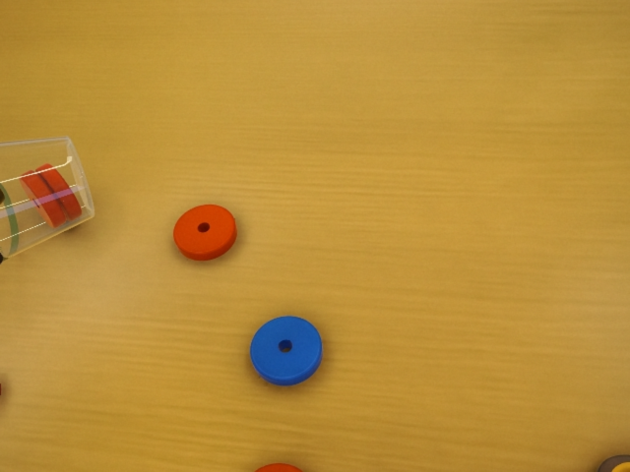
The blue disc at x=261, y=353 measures 3.8 cm across.
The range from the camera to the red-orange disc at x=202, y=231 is 43.5 cm.
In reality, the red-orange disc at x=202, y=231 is 3.8 cm wide.
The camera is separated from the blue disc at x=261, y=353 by 37.2 cm.
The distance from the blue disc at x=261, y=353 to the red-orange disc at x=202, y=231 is 9.9 cm.
